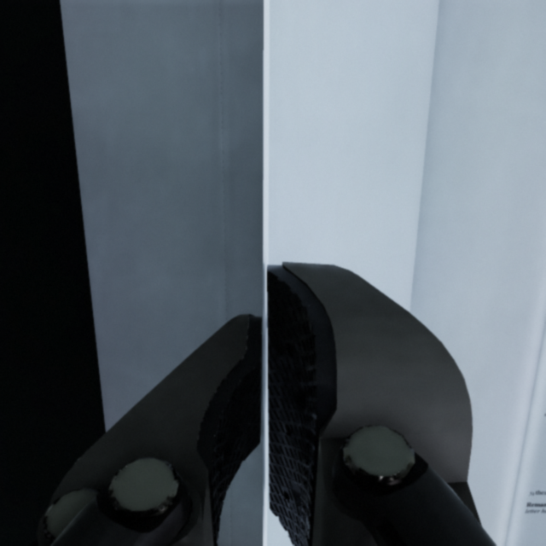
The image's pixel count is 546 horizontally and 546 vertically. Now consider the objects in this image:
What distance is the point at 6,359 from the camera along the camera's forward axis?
0.251 metres

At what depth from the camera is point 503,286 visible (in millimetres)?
209

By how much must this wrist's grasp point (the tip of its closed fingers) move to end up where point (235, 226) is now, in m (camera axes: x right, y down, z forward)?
(-0.013, -0.029, 0.104)

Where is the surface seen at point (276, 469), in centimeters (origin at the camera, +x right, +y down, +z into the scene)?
(0.1, 3.7, 10.8)

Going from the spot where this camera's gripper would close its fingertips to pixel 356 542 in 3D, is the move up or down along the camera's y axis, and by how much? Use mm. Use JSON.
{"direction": "down", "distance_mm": 20}

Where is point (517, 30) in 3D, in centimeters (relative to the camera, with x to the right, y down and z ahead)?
(7.7, -7.7, 17.9)

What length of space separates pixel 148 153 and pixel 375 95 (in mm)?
94

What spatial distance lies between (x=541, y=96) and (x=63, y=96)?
17.0 centimetres

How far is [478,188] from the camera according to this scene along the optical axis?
194 millimetres

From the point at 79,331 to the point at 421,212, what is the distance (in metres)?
0.151

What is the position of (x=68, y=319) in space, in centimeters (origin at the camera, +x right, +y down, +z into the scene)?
(-8.8, 2.0, 24.4)

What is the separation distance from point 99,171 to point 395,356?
17.8cm

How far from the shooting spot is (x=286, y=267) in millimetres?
85

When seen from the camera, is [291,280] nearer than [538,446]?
Yes

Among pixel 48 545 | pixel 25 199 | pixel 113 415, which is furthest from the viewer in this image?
pixel 113 415

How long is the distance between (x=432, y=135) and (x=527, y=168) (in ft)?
0.125

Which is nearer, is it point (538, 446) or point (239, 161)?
point (239, 161)

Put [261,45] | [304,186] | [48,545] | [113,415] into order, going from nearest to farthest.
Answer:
[48,545] → [304,186] → [261,45] → [113,415]

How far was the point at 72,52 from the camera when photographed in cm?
20.7

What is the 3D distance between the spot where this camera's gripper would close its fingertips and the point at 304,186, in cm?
4.8

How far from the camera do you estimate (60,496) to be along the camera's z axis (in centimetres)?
7.2

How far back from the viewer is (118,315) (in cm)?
24.1

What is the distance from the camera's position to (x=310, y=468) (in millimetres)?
84

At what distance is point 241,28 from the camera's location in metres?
0.199

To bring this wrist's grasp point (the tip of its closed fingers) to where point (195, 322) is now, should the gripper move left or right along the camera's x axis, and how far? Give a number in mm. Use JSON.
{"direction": "left", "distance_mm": 31}

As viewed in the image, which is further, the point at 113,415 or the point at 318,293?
the point at 113,415
